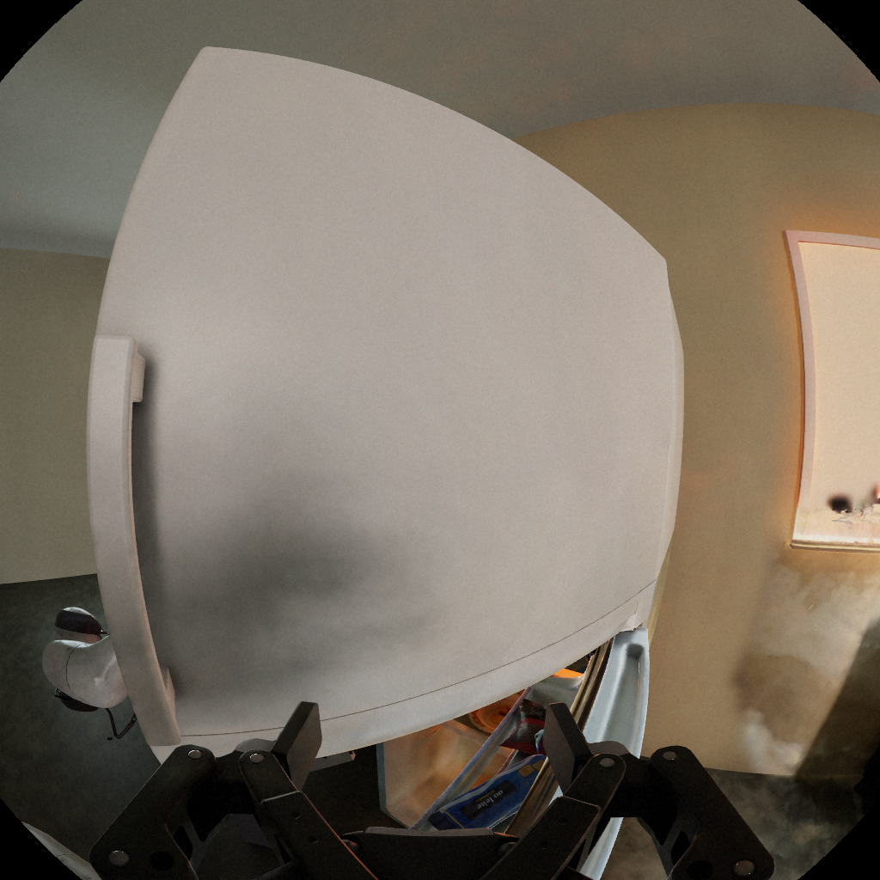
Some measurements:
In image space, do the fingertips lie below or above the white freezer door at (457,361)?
The fingertips appear below the white freezer door at (457,361) in the photo.
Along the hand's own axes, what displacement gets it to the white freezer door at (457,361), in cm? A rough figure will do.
Should be 1 cm right, 18 cm up and 10 cm forward.
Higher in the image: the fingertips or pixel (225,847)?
In the image, the fingertips appear higher than pixel (225,847).
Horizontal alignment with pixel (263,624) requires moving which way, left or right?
For pixel (263,624), it's left.
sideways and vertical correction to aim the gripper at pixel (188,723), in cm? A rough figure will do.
Needs 15 cm left and 6 cm down to point at pixel (188,723).
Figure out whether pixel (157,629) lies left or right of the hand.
Easy: left.
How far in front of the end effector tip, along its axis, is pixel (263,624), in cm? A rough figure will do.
6 cm or so.
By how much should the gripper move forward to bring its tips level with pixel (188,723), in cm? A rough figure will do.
Something like 4 cm.
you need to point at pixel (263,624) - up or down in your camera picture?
Up, in the camera frame.
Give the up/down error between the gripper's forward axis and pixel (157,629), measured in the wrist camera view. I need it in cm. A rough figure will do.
Offset is 1 cm up.
